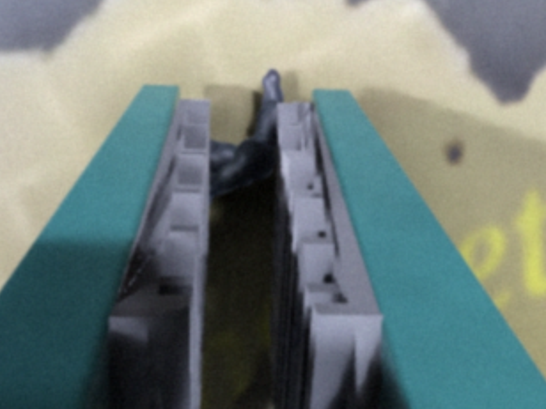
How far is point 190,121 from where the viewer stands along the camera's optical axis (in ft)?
0.227

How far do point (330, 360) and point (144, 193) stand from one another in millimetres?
20

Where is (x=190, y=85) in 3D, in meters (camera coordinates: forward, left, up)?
(0.086, 0.010, 0.014)

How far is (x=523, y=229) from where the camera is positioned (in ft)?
0.302

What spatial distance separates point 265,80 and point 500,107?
2.9cm

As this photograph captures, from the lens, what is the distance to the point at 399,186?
0.178 feet

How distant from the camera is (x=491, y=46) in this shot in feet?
0.285

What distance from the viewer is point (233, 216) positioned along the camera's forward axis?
9.0 cm

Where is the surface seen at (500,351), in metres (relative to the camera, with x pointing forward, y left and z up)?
(0.036, -0.011, -0.007)

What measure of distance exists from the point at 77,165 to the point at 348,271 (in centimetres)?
5.3

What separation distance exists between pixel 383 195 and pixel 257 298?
0.139ft

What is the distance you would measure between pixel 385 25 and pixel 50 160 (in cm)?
4.3

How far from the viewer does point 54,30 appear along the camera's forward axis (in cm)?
8.4

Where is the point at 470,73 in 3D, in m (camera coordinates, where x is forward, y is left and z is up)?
(0.088, -0.024, 0.016)

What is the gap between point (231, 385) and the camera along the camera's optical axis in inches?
3.72

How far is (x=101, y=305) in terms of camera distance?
0.038 m

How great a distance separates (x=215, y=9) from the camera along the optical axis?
84 mm

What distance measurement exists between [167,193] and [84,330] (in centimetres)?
1.8
